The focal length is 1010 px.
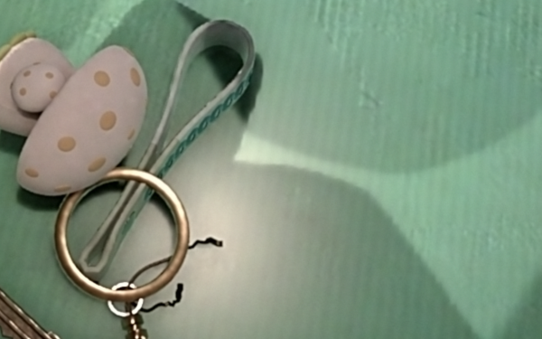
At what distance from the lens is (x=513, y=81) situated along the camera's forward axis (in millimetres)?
279

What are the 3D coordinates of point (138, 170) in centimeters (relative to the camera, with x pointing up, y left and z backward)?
(0.0, 3.1, -23.8)

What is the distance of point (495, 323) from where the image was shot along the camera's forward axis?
0.249 m

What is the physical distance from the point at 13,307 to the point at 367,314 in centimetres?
8.4

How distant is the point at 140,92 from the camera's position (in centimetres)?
23.2

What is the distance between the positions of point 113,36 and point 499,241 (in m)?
0.114

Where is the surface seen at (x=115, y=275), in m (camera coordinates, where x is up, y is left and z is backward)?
(-0.025, 0.037, -0.241)

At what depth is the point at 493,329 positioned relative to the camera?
0.814 ft

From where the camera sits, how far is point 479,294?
25.2 centimetres

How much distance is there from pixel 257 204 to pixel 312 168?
0.70 inches

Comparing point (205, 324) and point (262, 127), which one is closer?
point (205, 324)

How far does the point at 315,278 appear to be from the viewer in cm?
24.8

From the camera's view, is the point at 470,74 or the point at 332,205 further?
the point at 470,74

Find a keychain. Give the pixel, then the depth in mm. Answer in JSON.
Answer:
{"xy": [73, 132], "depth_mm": 219}

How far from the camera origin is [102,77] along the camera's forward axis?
0.734ft

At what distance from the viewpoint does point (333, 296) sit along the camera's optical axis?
0.246m

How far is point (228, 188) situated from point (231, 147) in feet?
0.038
